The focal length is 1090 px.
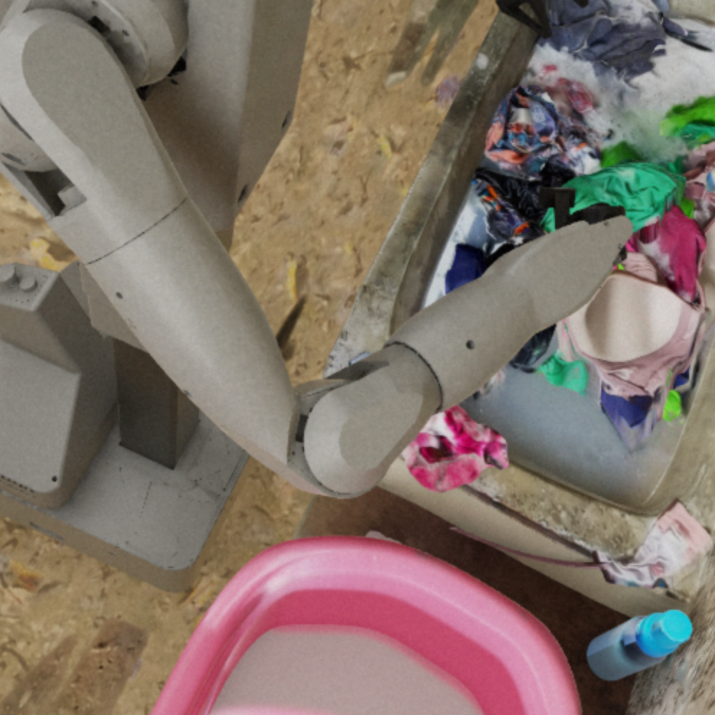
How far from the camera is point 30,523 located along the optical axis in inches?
88.35

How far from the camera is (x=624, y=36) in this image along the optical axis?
69.90 inches

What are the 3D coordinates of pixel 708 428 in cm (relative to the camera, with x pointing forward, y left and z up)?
(148.4, -48.1, -9.8)

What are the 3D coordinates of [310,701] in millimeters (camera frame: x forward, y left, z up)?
(1264, 55, -403)

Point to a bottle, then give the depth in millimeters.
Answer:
(620, 660), 1339 millimeters

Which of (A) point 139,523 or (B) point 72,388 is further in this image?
(A) point 139,523

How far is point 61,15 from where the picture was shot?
0.91 meters

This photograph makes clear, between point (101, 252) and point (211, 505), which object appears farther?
point (211, 505)

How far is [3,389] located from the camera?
2011 mm

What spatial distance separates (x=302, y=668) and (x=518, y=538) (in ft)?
1.10

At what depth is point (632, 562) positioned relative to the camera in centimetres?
135.1

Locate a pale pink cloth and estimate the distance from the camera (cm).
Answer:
[666,534], 137.6 cm

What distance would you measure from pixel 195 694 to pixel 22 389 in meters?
1.01

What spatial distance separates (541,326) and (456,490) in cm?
28.6

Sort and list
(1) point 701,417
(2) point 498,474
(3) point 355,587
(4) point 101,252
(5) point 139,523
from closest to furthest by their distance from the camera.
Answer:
(4) point 101,252 < (3) point 355,587 < (2) point 498,474 < (1) point 701,417 < (5) point 139,523

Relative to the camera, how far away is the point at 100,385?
6.776ft

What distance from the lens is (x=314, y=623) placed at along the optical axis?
1301 mm

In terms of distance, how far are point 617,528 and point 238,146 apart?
2.226 feet

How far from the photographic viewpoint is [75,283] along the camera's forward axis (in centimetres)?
215.1
